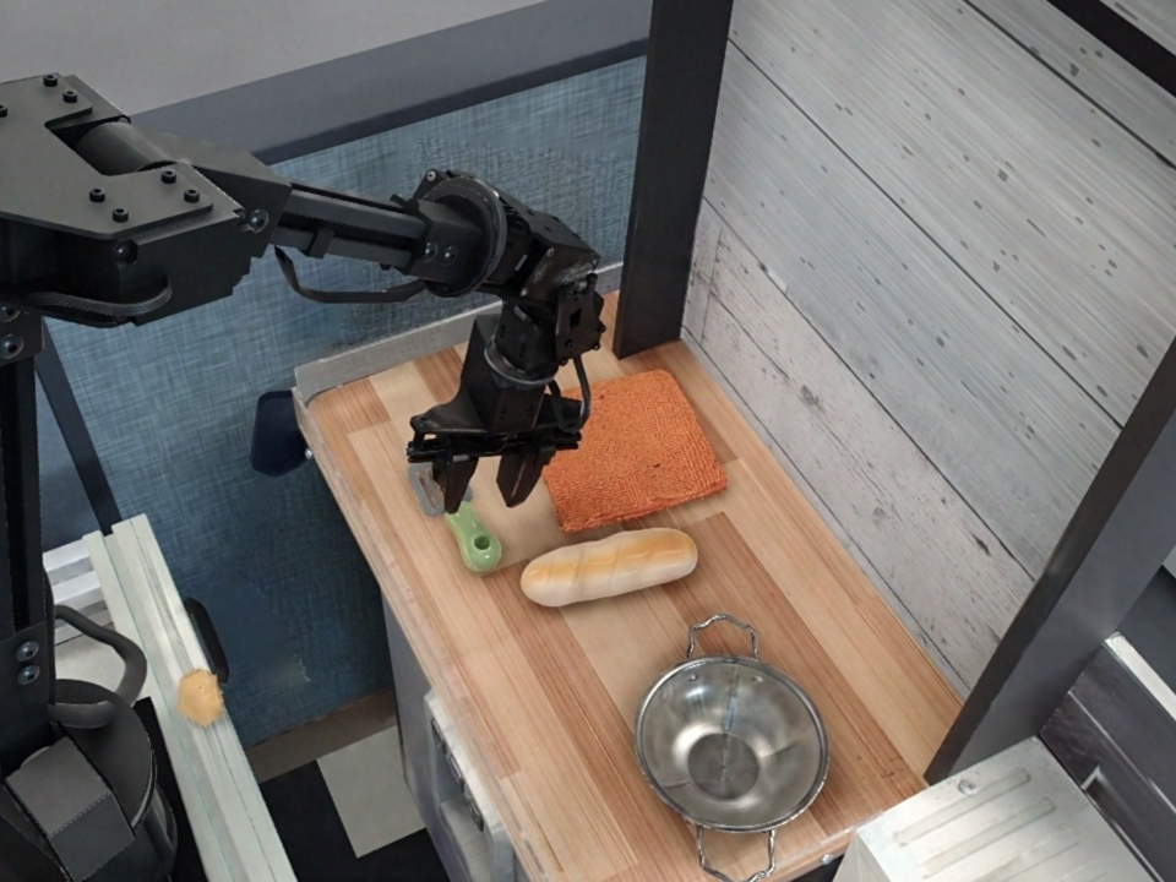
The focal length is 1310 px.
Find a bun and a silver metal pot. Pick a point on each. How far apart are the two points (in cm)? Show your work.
Bun: pixel (587, 573), depth ~ 72.5 cm
Silver metal pot: pixel (713, 752), depth ~ 68.2 cm
Difference across the image ~ 10.9 cm
Depth difference = 72.5 - 68.2 = 4.3 cm
Distance = sqrt(difference across the image**2 + depth difference**2) = sqrt(10.9**2 + 4.3**2) = 11.7 cm
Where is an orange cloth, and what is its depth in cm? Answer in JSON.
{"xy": [635, 475], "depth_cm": 78.7}
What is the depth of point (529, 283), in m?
0.59
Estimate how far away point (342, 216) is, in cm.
48.4
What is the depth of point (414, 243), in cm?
52.6
